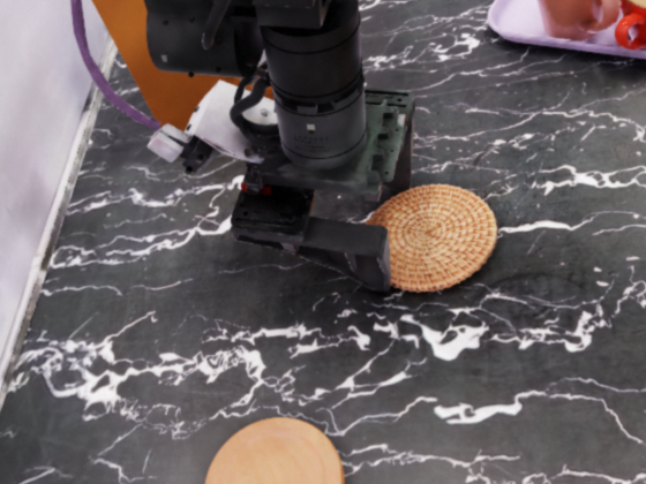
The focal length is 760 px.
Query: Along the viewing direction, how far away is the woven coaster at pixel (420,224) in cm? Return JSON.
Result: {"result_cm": 57.6}
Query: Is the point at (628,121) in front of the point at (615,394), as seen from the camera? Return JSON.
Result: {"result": false}
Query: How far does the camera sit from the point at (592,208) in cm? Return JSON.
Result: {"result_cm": 55.8}
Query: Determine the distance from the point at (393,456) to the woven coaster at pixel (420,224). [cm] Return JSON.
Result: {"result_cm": 18.1}
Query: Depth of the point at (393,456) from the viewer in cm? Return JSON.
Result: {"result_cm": 47.4}
